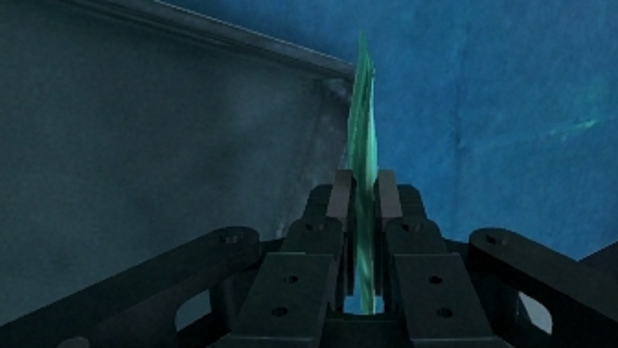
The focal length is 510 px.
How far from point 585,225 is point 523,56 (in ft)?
0.745

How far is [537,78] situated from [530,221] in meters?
0.138

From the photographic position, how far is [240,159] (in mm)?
300

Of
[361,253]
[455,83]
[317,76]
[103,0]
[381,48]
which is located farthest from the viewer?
[455,83]

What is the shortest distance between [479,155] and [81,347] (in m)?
0.357

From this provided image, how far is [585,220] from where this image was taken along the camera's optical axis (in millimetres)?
500

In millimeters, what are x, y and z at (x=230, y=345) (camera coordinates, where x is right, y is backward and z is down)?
(-10, -68, 22)

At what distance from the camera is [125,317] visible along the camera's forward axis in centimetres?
9.0

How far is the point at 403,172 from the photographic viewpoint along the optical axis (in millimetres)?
363

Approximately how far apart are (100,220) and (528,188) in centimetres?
34.2

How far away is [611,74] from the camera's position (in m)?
0.436

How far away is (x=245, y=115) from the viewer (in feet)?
0.956

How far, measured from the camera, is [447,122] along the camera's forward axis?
366mm

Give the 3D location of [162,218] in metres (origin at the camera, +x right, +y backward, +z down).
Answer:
(-0.079, -0.292, 0.024)

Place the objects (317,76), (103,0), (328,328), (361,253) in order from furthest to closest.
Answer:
1. (317,76)
2. (103,0)
3. (361,253)
4. (328,328)

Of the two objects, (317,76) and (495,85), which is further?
(495,85)

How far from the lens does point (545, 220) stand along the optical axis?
0.467m

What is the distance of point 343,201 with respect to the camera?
131 millimetres

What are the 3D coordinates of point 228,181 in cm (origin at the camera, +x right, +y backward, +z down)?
(-4.5, -30.1, 0.4)

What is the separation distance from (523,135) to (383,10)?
7.05 inches

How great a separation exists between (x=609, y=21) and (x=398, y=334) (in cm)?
43.5

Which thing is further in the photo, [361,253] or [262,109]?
[262,109]

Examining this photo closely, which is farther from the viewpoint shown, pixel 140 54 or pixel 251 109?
pixel 251 109
